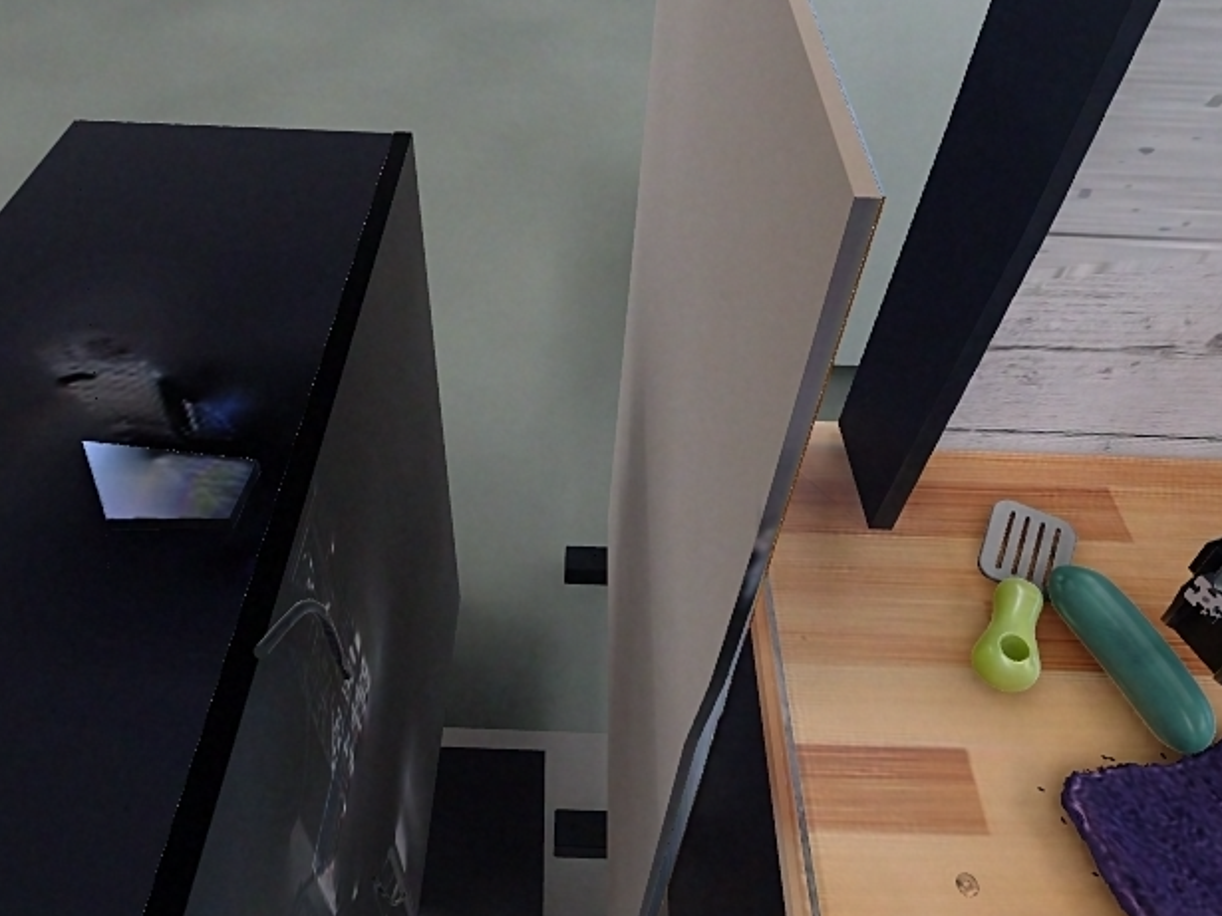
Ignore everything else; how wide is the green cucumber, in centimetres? 2.3 cm
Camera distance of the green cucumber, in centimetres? 33.1 cm
